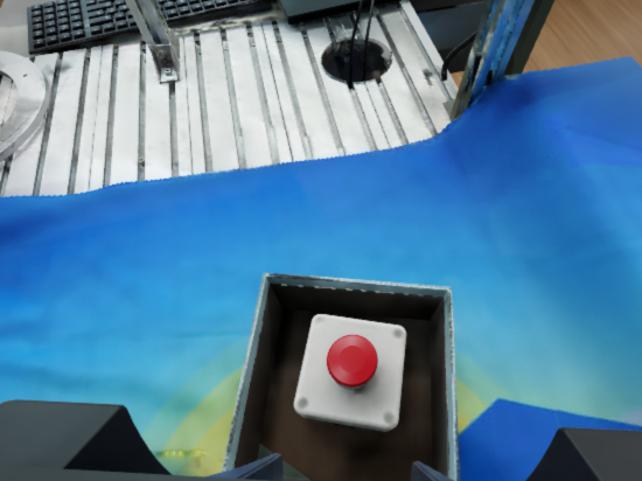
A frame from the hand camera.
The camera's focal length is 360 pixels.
Input: Depth to the button box at pixel x=336, y=348, please. A rough figure will do. Tell me briefly.
Output: Maybe 23 cm.
Input: How wide is the button box at pixel x=336, y=348 from the gripper's point of view? A rough figure will do. Tell me briefly.
Output: roughly 7 cm
